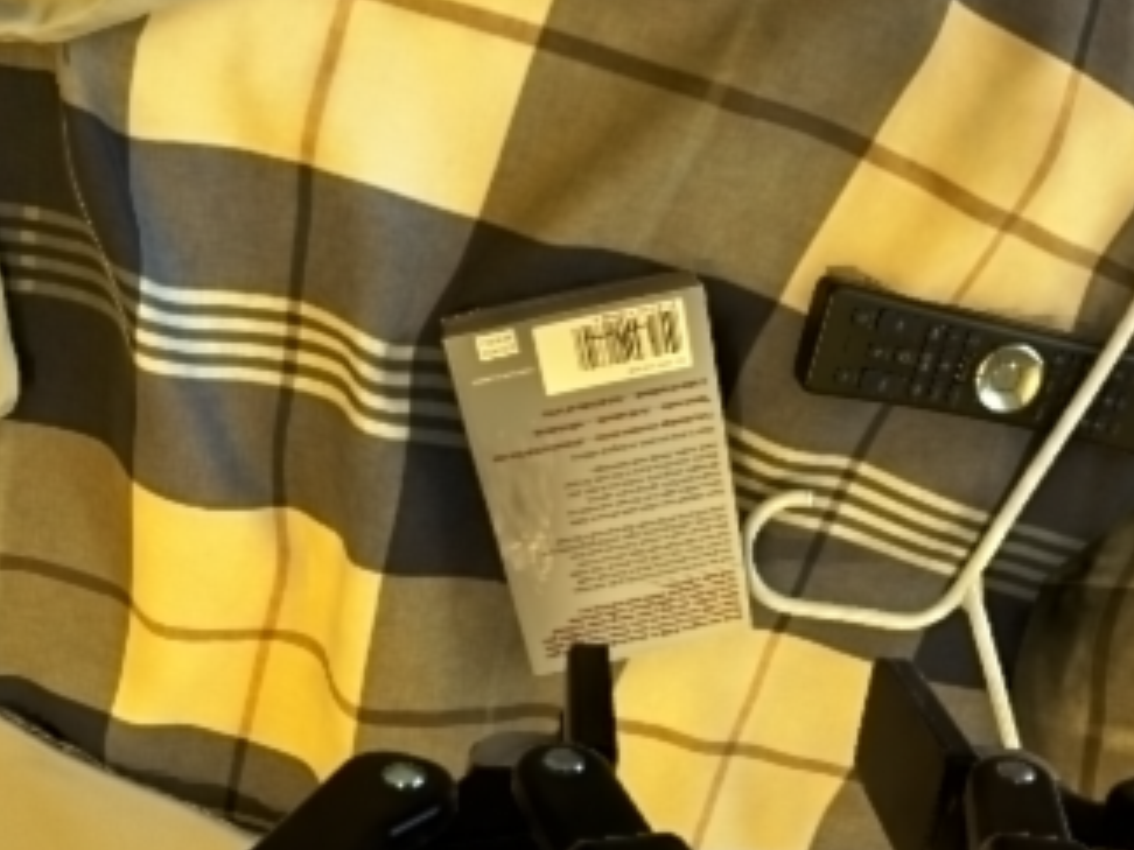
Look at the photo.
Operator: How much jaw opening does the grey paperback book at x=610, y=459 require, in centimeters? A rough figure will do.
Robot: 10 centimeters.
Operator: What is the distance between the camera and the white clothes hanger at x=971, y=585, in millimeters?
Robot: 446 millimeters.
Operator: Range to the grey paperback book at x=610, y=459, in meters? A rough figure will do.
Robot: 0.43 meters.
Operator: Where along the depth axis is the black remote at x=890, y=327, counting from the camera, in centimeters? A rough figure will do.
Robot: 42 centimeters.
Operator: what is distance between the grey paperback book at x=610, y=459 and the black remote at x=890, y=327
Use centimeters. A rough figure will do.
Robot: 13 centimeters.
